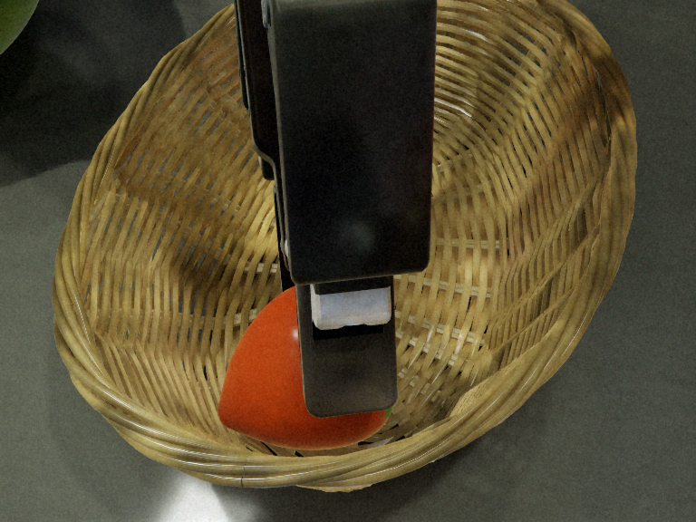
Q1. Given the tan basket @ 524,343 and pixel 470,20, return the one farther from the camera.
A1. pixel 470,20

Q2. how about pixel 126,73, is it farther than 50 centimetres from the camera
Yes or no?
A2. no

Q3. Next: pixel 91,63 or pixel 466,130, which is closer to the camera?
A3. pixel 466,130

